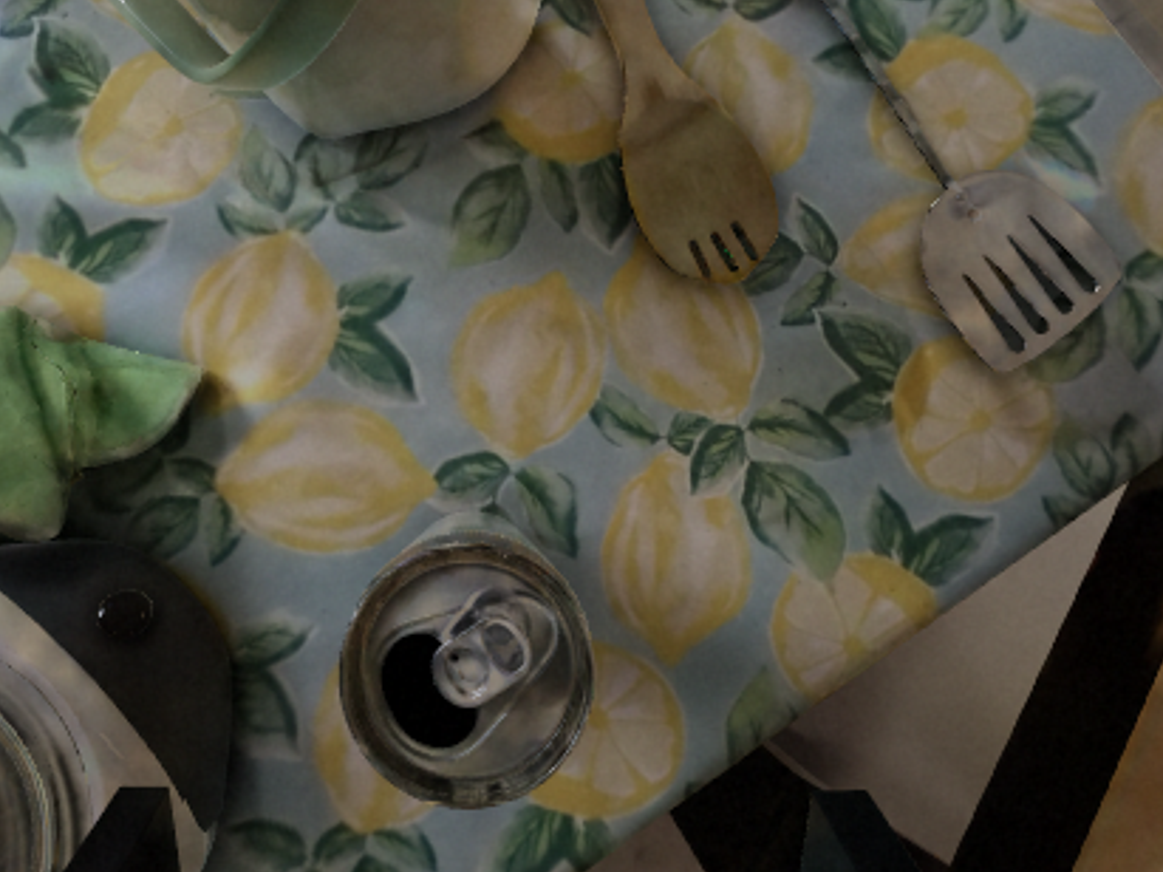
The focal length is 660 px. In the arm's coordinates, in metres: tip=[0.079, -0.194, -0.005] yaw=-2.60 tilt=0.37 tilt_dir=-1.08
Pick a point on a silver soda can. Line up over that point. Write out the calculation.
Silver soda can: pixel (420, 669)
Going straight down, the gripper lands at: (484, 702)
Offset right in the picture ≈ -0.016 m
Offset up in the picture ≈ 0.001 m
Picture right, in the arm's axes = (cos(yaw), sin(yaw)) = (cos(-2.60), sin(-2.60)) = (-0.857, -0.516)
Picture up, in the arm's axes = (-sin(yaw), cos(yaw)) = (0.516, -0.857)
Move = offset right × picture right + offset up × picture up = -0.016 × (-0.857, -0.516) + 0.001 × (0.516, -0.857) = (0.014, 0.007) m
New position = tip + move = (0.079, -0.194) + (0.014, 0.007) = (0.093, -0.187) m
Length of the move = √(0.014² + 0.007²) = 0.016 m
Lined up already (within 0.02 m)? 0.016 < 0.02, so yes
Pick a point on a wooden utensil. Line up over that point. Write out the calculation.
Wooden utensil: pixel (674, 142)
Going straight down, the gripper lands at: (484, 702)
Offset right in the picture ≈ 0.091 m
Offset up in the picture ≈ 0.206 m
Picture right, in the arm's axes = (cos(yaw), sin(yaw)) = (cos(-2.60), sin(-2.60)) = (-0.857, -0.516)
Picture up, in the arm's axes = (-sin(yaw), cos(yaw)) = (0.516, -0.857)
Move = offset right × picture right + offset up × picture up = 0.091 × (-0.857, -0.516) + 0.206 × (0.516, -0.857) = (0.028, -0.223) m
New position = tip + move = (0.079, -0.194) + (0.028, -0.223) = (0.107, -0.417) m
Length of the move = √(0.028² + (-0.223)²) = 0.225 m
Lined up already (within 0.02 m)? 0.225 ≥ 0.02, so no
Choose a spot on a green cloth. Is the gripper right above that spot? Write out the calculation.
Green cloth: pixel (24, 417)
Going straight down, the gripper lands at: (484, 702)
Offset right in the picture ≈ -0.178 m
Offset up in the picture ≈ 0.072 m
Picture right, in the arm's axes = (cos(yaw), sin(yaw)) = (cos(-2.60), sin(-2.60)) = (-0.857, -0.516)
Picture up, in the arm's axes = (-sin(yaw), cos(yaw)) = (0.516, -0.857)
Move = offset right × picture right + offset up × picture up = -0.178 × (-0.857, -0.516) + 0.072 × (0.516, -0.857) = (0.190, 0.030) m
New position = tip + move = (0.079, -0.194) + (0.190, 0.030) = (0.269, -0.164) m
Length of the move = √(0.190² + 0.030²) = 0.192 m
Lined up (within 0.02 m)? 0.192 ≥ 0.02, so no
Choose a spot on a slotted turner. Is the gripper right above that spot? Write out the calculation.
Slotted turner: pixel (988, 196)
Going straight down, the gripper lands at: (484, 702)
Offset right in the picture ≈ 0.241 m
Offset up in the picture ≈ 0.181 m
Picture right, in the arm's axes = (cos(yaw), sin(yaw)) = (cos(-2.60), sin(-2.60)) = (-0.857, -0.516)
Picture up, in the arm's axes = (-sin(yaw), cos(yaw)) = (0.516, -0.857)
Move = offset right × picture right + offset up × picture up = 0.241 × (-0.857, -0.516) + 0.181 × (0.516, -0.857) = (-0.113, -0.279) m
New position = tip + move = (0.079, -0.194) + (-0.113, -0.279) = (-0.034, -0.473) m
Length of the move = √((-0.113)² + (-0.279)²) = 0.301 m
Lined up (within 0.02 m)? 0.301 ≥ 0.02, so no
